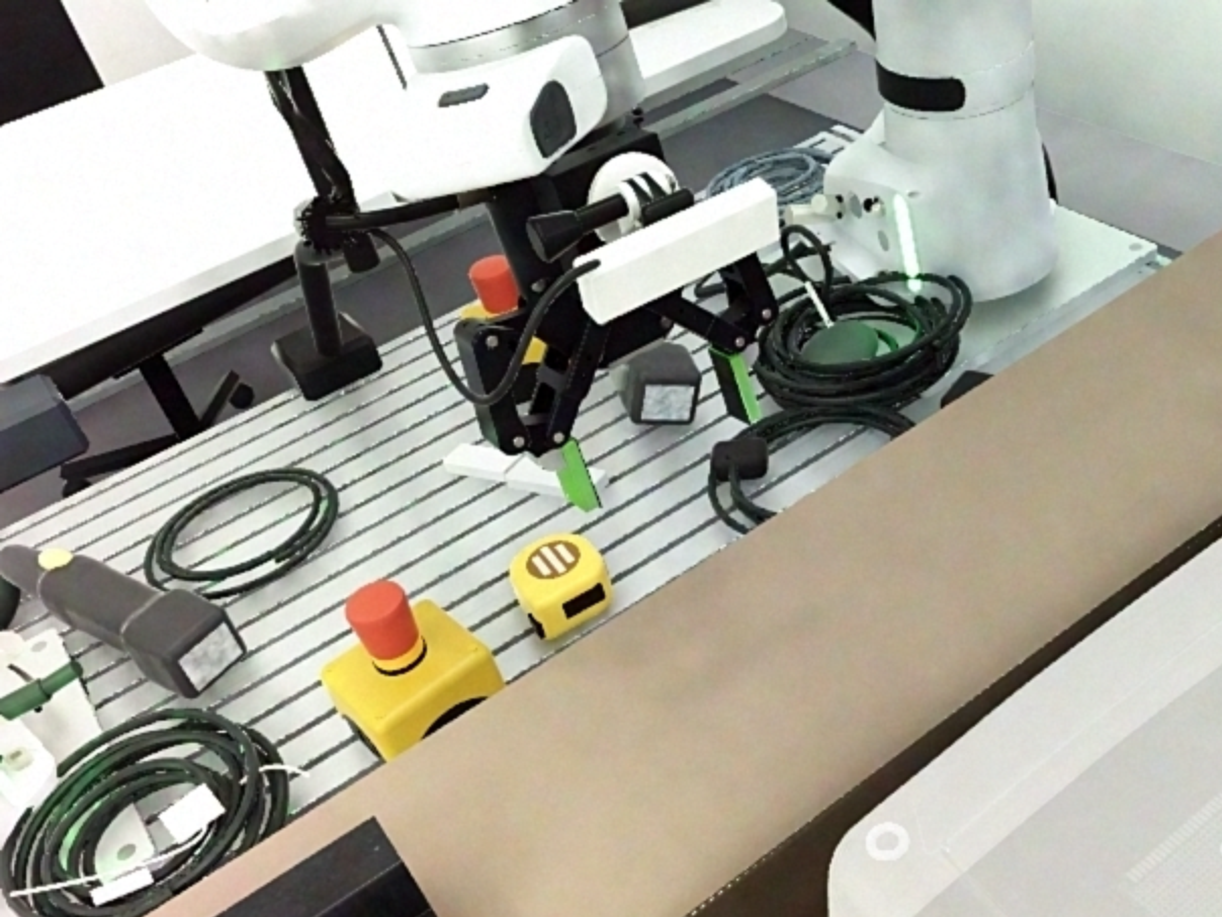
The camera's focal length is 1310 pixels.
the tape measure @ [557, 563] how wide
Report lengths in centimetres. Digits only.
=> 5.8
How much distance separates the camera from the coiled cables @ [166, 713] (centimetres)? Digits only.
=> 77.5
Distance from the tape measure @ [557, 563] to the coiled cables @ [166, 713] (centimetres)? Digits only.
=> 24.3
